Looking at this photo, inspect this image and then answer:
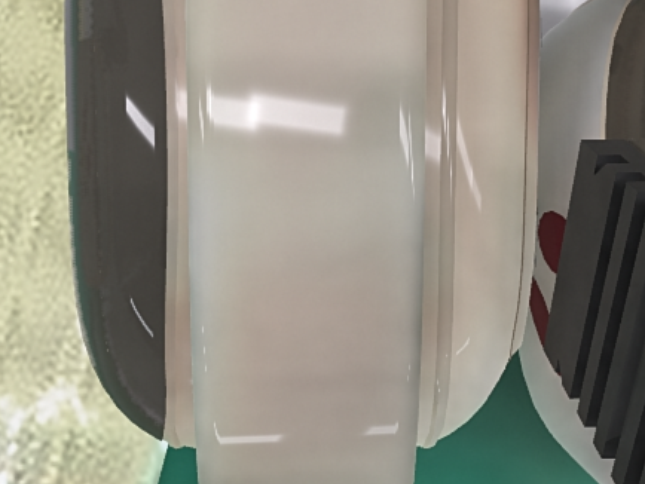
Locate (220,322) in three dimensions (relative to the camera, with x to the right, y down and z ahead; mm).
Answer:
(-9, 7, 60)

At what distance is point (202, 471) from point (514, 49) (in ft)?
0.239

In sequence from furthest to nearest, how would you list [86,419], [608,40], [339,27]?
[86,419] > [608,40] > [339,27]

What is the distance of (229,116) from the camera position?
5.8 cm

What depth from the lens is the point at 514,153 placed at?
0.106m

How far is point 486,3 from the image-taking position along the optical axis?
99 mm

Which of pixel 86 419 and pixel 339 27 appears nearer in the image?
pixel 339 27

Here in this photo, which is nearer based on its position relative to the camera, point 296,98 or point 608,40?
point 296,98

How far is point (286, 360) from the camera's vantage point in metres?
0.061

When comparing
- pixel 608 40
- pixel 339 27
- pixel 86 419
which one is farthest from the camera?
pixel 86 419

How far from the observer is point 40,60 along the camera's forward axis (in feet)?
0.569

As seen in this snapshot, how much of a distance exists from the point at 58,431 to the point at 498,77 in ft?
0.456

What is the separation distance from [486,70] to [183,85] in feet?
0.137

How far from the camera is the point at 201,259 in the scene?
0.196ft

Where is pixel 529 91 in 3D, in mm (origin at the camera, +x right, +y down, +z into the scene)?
(31, -22, 108)

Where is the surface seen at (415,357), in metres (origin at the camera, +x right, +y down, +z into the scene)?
(0.008, 0.010, 0.062)

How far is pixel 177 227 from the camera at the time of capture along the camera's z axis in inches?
3.84

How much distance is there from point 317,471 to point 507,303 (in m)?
0.053

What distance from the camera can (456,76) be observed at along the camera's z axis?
0.098m

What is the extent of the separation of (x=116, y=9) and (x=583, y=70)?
74mm

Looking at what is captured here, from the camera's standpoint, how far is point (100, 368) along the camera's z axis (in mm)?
108

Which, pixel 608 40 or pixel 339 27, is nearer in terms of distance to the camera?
pixel 339 27
